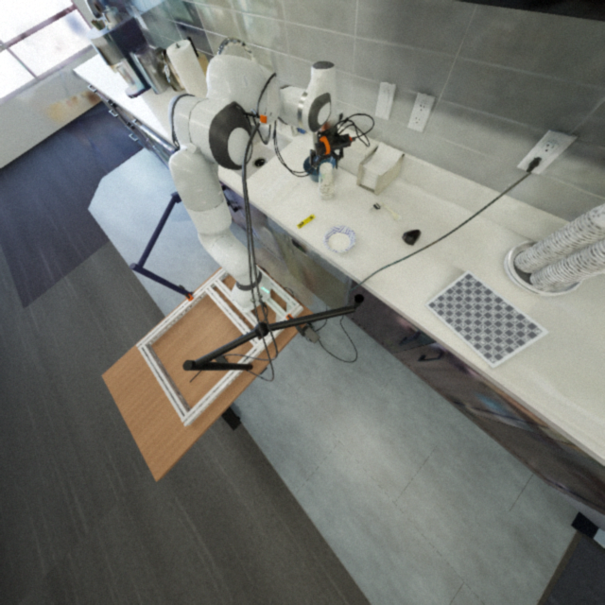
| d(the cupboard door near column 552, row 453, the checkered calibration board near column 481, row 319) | 704 mm. |
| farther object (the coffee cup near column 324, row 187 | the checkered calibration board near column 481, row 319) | The coffee cup. |
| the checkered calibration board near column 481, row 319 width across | 206 mm. |
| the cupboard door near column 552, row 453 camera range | 808 mm. |
